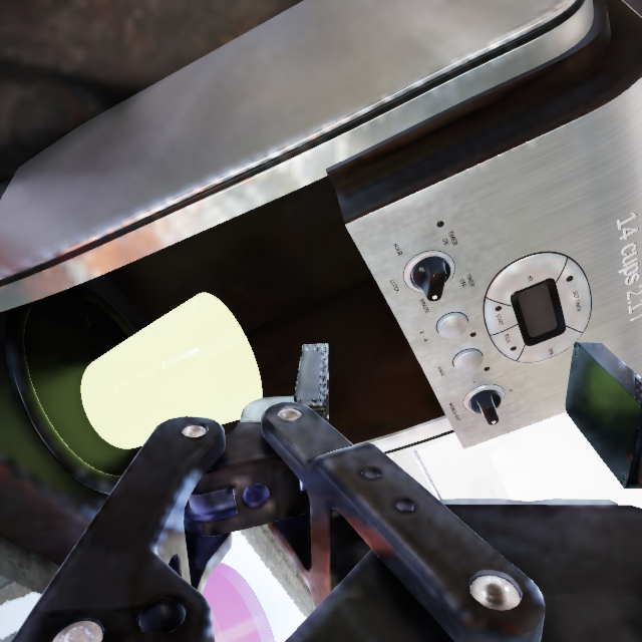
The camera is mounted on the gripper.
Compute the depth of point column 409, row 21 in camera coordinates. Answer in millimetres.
249
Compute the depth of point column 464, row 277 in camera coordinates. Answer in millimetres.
231
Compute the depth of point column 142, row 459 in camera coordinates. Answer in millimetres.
104
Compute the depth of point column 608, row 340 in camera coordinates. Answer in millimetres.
264
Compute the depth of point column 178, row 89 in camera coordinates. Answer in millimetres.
331
